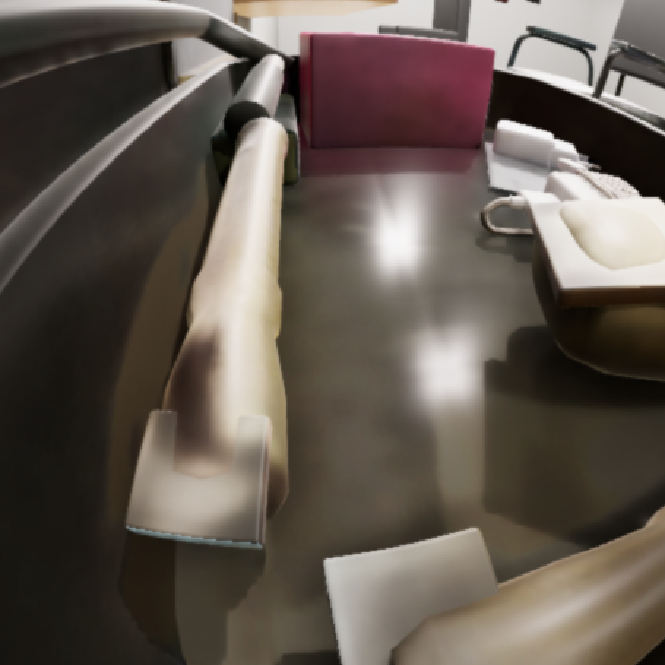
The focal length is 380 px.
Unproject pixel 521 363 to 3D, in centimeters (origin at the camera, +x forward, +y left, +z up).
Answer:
(9.8, -5.2, -0.9)

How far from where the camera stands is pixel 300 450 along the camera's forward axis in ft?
0.27

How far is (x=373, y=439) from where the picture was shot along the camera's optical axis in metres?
0.08

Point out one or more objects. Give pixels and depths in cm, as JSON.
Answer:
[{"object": "long beige stick", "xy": [200, 475], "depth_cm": 4.9}, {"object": "pink box", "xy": [348, 100], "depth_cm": 19.8}, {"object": "small white block", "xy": [529, 145], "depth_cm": 19.8}]

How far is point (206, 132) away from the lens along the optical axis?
0.488ft

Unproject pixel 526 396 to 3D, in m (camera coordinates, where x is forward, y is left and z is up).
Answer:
(0.090, -0.050, -0.017)

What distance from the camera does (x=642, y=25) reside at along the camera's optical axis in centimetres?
71.5

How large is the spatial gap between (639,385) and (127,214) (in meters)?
0.14

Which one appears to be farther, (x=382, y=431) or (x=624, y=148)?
(x=624, y=148)

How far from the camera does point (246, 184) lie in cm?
10.3

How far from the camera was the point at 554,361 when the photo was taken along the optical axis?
0.10m

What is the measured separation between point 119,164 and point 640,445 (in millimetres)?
145

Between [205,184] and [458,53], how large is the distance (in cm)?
17.5

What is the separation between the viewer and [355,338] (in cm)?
10.5

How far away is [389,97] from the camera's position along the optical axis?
20.0 centimetres

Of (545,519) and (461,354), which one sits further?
(461,354)

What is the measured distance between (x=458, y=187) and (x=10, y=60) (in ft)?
0.62
